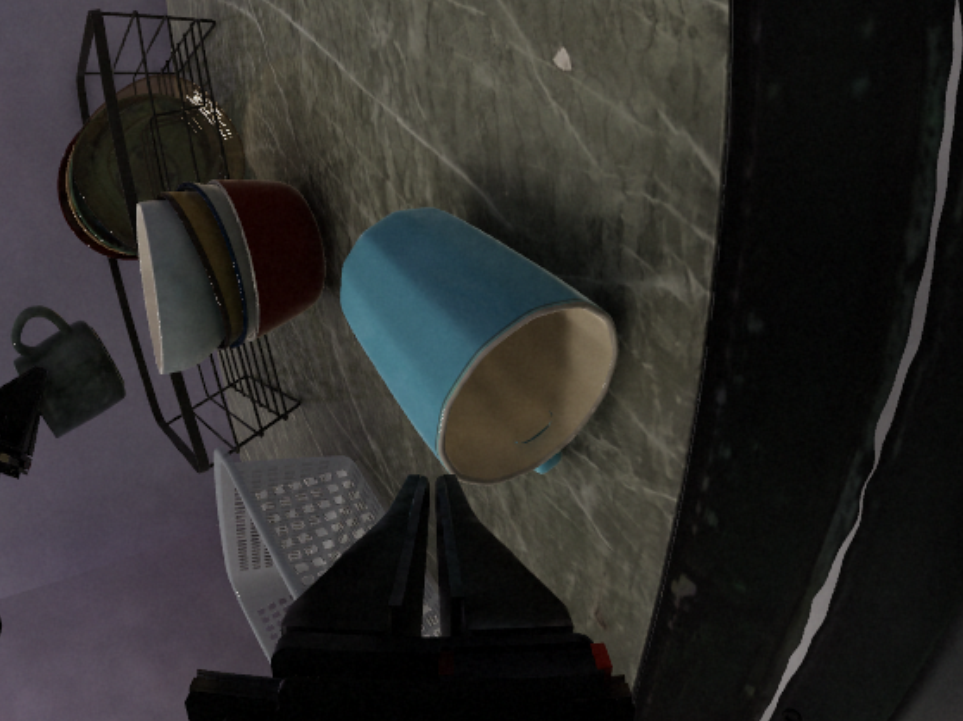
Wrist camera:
Compute the displacement from the fingertips to the light blue mug near (x=418, y=318) in the end-effector frame. [centimetres]
=> left: 0.6, up: 5.0, forward: 5.5
Please say if the dark red bowl near (x=282, y=211) is on the left or right of the tool.
=> left
How far sideways must you move the gripper to be aligned with the light grey plastic bin near (x=266, y=473) (centimetres)?
=> left: 12.6
How big is the gap between the gripper tips and the bowl near (x=178, y=276) (centimetres)? Leave out the unit.
=> 26.0
how far r the fingers from point (x=513, y=71)
[centimetres] Leave out the unit.
=> 17.6
Give the horizontal offset in the image from the fingertips to point (x=682, y=219). [centimetres]
=> right: 8.4
how much up/down does the arm need to go, in the end effector's frame, to face the dark red bowl near (x=282, y=211) straight on
[centimetres]
=> up: 8.1
